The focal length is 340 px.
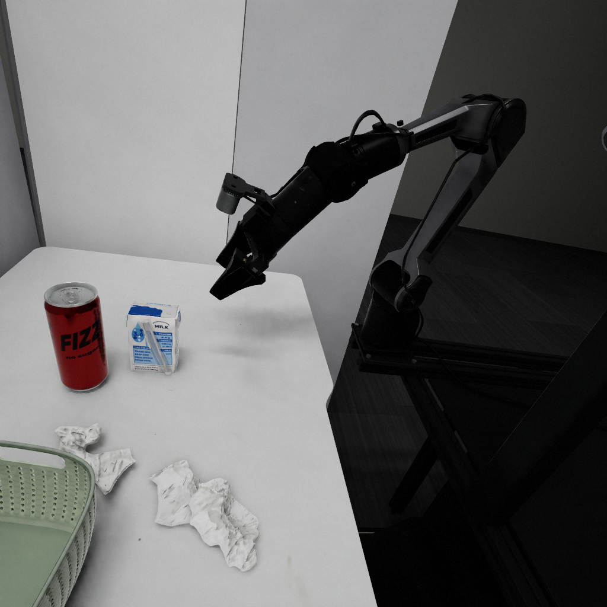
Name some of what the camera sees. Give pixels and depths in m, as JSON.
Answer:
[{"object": "white crumpled tissue", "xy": [227, 516], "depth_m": 0.372}, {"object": "red drink can", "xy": [83, 347], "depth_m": 0.429}]

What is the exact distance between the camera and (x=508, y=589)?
16.00 inches

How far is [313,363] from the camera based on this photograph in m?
0.620

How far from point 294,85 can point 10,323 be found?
683 millimetres

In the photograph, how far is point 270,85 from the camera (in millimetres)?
702

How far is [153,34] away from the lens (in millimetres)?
626

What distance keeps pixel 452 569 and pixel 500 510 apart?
439 millimetres

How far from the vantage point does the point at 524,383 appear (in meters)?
0.732

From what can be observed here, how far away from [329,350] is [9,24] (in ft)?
3.319

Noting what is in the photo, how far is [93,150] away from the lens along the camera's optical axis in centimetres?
70.6

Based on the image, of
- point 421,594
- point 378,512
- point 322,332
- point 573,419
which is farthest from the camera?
point 378,512

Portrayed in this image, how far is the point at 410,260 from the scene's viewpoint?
1.926 feet

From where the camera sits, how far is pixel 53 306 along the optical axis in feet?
1.293

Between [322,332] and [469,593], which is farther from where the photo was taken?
[322,332]

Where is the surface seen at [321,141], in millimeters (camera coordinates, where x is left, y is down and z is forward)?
(-41, -368, 775)

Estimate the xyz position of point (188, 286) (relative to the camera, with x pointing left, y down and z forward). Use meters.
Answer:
(0.251, -0.037, 0.748)

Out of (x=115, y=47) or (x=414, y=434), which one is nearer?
(x=115, y=47)

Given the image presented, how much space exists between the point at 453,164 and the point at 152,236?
2.188 ft
